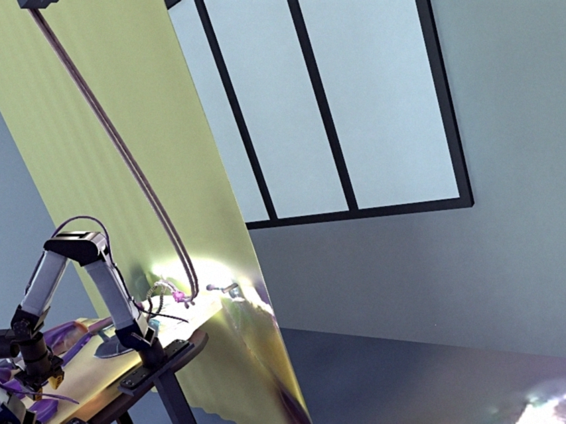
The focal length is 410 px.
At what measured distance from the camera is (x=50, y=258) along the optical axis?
1047 mm

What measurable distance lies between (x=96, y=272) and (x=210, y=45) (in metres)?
1.478

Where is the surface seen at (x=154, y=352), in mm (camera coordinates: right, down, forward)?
(-350, 385, 1130)

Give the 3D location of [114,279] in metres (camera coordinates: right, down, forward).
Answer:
(-0.439, 0.176, 1.085)

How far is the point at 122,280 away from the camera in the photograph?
1.099 meters

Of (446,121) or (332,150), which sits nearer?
(446,121)

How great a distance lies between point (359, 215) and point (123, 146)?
1264mm

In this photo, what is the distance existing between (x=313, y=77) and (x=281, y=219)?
0.808 meters

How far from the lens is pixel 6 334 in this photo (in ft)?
3.537

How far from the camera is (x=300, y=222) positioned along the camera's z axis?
7.261 ft

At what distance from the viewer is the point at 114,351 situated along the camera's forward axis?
1.347 meters

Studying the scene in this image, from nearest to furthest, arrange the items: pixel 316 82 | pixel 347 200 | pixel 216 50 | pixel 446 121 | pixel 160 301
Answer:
pixel 160 301
pixel 446 121
pixel 316 82
pixel 347 200
pixel 216 50

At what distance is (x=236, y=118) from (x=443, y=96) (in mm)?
1094

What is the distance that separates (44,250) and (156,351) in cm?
39.2

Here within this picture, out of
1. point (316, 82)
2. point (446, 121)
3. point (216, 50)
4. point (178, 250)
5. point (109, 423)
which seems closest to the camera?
point (178, 250)

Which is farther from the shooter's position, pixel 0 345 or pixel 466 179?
pixel 466 179

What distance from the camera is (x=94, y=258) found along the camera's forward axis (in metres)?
1.043

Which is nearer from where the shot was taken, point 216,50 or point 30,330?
point 30,330

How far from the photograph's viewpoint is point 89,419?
1.143 metres

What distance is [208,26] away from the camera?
6.864 feet

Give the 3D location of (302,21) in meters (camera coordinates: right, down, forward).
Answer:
(0.087, -0.836, 1.784)

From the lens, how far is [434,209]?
1730mm

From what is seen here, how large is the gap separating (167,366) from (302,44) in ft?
4.641
